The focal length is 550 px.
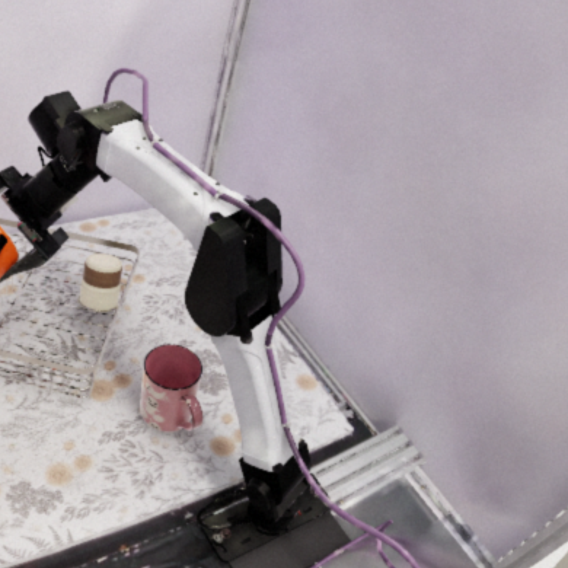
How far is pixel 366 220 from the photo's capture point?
920 mm

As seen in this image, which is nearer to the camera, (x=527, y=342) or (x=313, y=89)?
(x=527, y=342)

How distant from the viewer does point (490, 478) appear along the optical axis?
0.797m

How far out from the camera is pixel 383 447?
0.914 meters

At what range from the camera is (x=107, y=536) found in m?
0.684

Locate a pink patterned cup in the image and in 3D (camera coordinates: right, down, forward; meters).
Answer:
[162,389], at (-0.173, 0.150, 0.754)

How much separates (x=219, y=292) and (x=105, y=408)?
0.423 meters

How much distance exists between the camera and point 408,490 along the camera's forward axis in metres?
0.852

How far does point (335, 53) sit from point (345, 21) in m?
0.061

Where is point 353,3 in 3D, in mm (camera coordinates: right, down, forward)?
(116, -466, 823)

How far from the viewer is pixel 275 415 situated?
2.046 ft

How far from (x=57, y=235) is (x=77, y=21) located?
0.453 m

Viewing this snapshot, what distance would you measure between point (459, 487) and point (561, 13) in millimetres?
739

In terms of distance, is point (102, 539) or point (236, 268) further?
point (102, 539)

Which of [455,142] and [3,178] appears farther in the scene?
[455,142]

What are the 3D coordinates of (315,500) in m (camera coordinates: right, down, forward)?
(0.049, 0.326, 0.782)

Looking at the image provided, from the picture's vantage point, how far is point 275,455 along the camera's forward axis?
24.93 inches

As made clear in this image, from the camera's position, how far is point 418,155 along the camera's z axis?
0.797 meters
